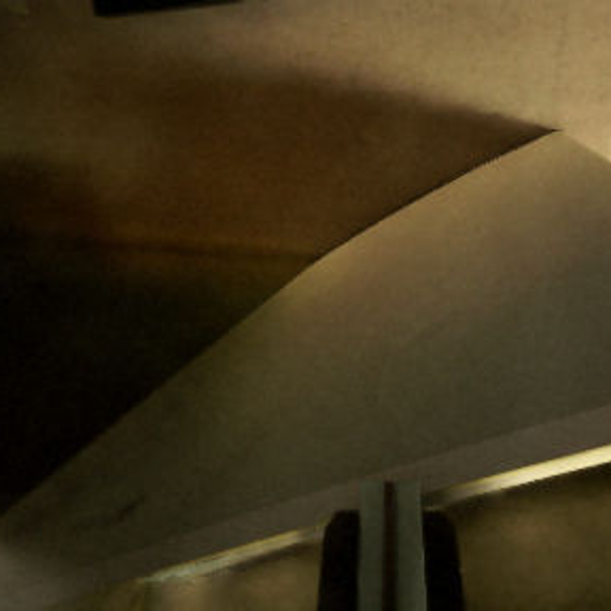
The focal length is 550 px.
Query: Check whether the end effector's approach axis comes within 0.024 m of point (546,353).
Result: no
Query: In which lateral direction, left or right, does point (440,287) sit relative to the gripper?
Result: right
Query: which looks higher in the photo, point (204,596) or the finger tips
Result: the finger tips
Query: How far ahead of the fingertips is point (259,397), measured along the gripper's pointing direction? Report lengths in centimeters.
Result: 12.2 cm
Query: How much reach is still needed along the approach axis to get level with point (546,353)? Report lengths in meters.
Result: 0.046 m
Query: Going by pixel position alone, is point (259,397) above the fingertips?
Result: yes
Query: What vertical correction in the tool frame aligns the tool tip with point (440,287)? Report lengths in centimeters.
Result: 3.4 cm down
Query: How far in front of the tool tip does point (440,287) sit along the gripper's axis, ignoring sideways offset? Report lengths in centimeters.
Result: 16.6 cm
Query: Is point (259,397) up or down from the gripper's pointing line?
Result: down
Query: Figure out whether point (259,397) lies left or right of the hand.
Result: left
